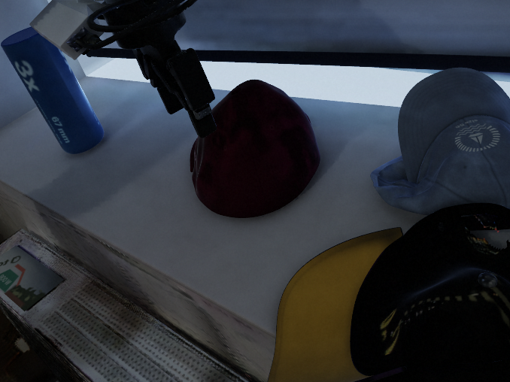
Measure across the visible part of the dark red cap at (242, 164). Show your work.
Real size ≈ 17.7 cm
Edge pixels: (203, 204), (300, 107)
Apparent size = √((300 − 203)² + (204 − 107)²) = 137 px
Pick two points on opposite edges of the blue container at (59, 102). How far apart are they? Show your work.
Real size ≈ 20.8 cm
Edge pixels: (26, 40), (90, 148)
Apparent size = √((90 − 26)² + (148 − 40)²) = 126 px
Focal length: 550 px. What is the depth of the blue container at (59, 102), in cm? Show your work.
Distance = focal length × real size / apparent size = 550 × 20.8 / 126 = 90.8 cm
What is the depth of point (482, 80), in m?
0.650
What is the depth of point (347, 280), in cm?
51.6
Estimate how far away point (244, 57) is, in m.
0.954
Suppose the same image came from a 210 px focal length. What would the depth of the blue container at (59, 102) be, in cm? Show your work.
Distance = focal length × real size / apparent size = 210 × 20.8 / 126 = 34.7 cm
